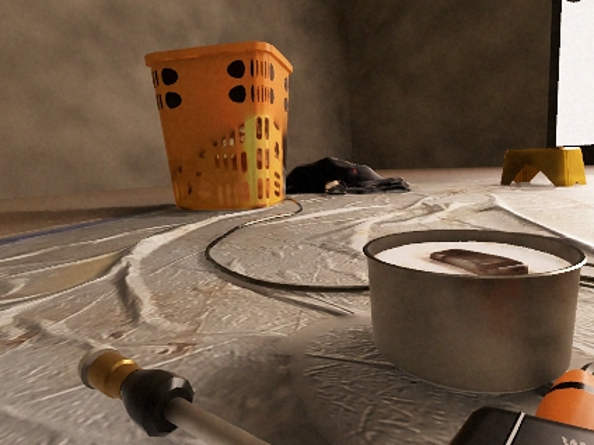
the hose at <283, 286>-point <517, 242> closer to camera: Point <517, 242>
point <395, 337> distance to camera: 22.3 cm
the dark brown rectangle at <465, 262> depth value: 22.3 cm
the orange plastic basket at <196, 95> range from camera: 104.4 cm
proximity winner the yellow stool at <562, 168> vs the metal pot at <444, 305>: The metal pot
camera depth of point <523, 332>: 19.1 cm
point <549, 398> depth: 13.7 cm
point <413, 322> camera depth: 21.0 cm
